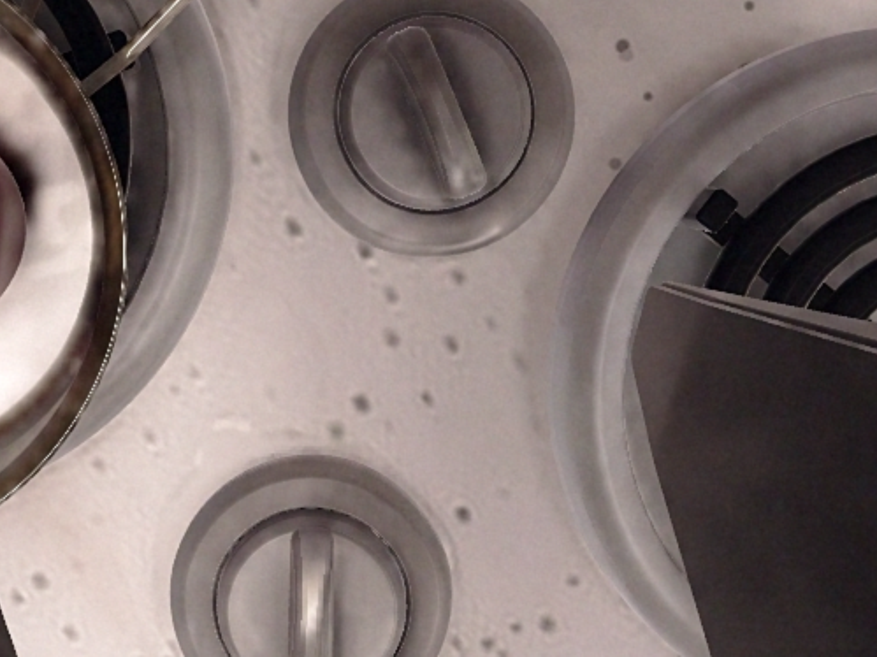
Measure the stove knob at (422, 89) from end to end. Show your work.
Actual size ≈ 3.5 cm
Endpoints: (391, 26), (477, 198)
Apparent size = sqrt((477 - 391)^2 + (198 - 26)^2) = 192 px
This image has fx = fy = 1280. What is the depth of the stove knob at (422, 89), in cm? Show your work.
Distance = focal length * actual size / apparent size = 1280 * 3.5 / 192 = 23.3 cm
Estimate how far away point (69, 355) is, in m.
0.223
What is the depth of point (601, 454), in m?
0.235
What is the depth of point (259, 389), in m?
0.246
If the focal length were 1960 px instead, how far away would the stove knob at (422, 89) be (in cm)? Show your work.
Distance = focal length * actual size / apparent size = 1960 * 3.5 / 192 = 35.7 cm
